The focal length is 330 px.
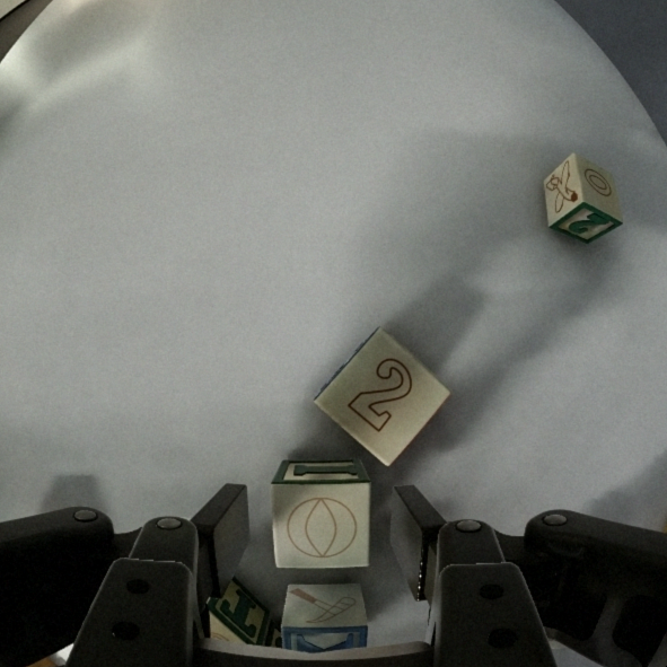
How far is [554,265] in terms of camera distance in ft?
0.444

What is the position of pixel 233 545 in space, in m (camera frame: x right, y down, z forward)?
(-0.027, 0.058, 0.074)

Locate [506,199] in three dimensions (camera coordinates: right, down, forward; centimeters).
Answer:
(8.6, -6.6, 13.9)

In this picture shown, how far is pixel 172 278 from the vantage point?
128 mm

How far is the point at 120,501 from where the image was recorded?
113 millimetres

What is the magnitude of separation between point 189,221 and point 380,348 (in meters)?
0.102

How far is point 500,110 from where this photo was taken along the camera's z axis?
5.88 inches

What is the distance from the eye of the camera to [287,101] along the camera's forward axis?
144mm

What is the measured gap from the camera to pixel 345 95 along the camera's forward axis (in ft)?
0.477

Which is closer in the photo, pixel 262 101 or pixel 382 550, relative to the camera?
pixel 382 550

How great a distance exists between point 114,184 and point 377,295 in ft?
0.481

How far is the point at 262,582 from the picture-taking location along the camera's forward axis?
0.363 feet

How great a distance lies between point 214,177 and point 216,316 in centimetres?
6.7

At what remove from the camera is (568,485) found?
120mm

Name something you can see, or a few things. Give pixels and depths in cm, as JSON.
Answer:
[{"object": "letter block", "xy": [573, 185], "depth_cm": 11.4}]

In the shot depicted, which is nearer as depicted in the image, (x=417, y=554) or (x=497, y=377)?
(x=417, y=554)

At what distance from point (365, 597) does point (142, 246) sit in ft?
0.610

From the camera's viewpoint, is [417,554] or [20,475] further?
[20,475]
